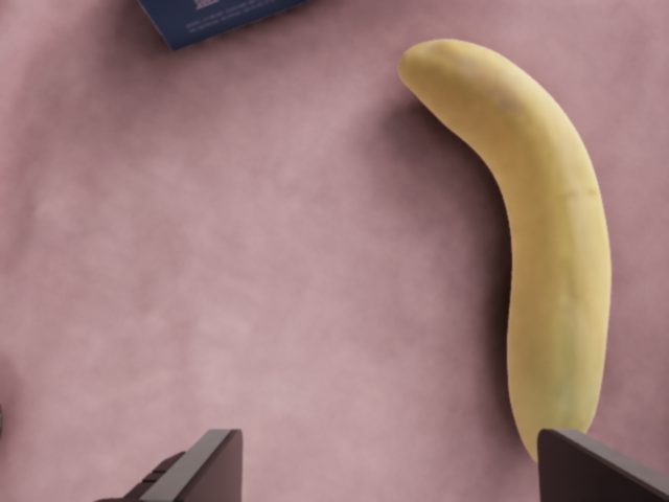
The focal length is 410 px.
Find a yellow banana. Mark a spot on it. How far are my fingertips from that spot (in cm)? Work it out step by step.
Where the fingertips would meet: at (390, 473), depth ~ 9.4 cm
Yellow banana: at (493, 111), depth ~ 17.3 cm
Ahead = object depth - fingertip depth = 17.3 - 9.4 = 7.9 cm
Right of the fingertips ~ 5.4 cm
Down from the fingertips ~ -10.9 cm
Straight-line distance = sqrt(ahead**2 + right**2 + down**2) = sqrt(7.9**2 + 5.4**2 + (-10.9)**2) = 14.5 cm
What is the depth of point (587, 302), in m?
0.162
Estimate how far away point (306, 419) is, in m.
0.190
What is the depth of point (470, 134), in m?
0.184
